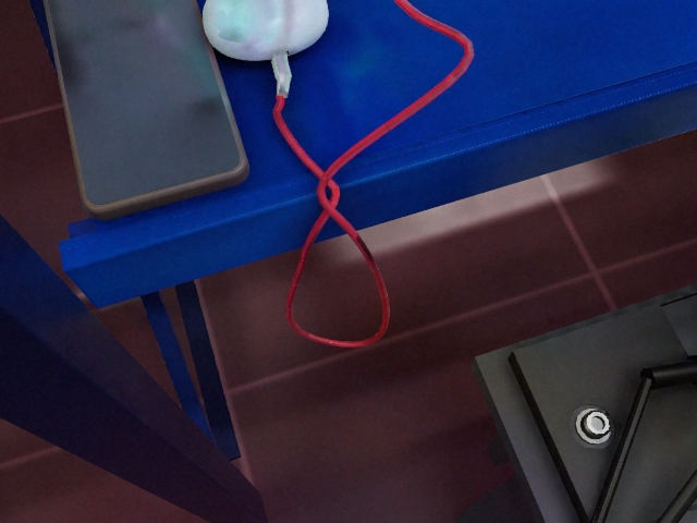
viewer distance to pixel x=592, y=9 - 15.1 in
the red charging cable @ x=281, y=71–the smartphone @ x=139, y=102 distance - 2.8 in
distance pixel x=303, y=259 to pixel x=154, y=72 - 4.7 in
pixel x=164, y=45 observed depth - 14.1 in
